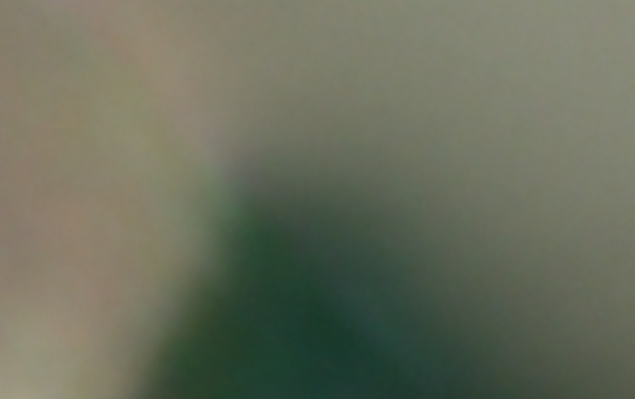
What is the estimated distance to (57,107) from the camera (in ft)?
0.317

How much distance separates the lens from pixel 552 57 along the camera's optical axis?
8.5 centimetres

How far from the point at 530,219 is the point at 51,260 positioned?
0.114ft

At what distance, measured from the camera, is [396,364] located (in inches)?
3.90

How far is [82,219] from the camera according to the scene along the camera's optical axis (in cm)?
10.1

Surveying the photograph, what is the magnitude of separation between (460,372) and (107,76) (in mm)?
31

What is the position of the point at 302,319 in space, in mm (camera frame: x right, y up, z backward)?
(-1, -8, -100)

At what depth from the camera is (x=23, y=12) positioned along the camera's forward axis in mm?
94

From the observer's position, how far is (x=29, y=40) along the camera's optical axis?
0.311 ft

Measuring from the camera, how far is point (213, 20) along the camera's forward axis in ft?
0.295

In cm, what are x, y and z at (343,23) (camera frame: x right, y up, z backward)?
(0.2, 1.1, -8.8)

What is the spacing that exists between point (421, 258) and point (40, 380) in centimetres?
3.4

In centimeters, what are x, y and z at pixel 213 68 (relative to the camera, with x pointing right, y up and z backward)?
(-0.7, 0.8, -9.2)

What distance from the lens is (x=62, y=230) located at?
102mm

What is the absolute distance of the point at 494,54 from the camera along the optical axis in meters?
0.086
